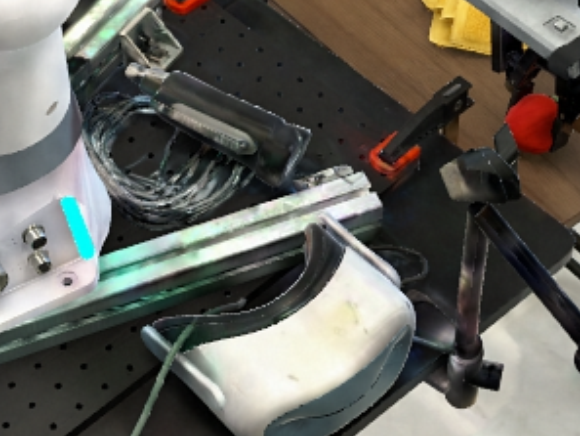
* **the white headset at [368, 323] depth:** 1.2 metres
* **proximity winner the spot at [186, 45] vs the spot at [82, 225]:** the spot at [82, 225]
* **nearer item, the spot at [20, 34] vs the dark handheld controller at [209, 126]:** the spot at [20, 34]
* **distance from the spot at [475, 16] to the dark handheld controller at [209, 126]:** 0.4 metres
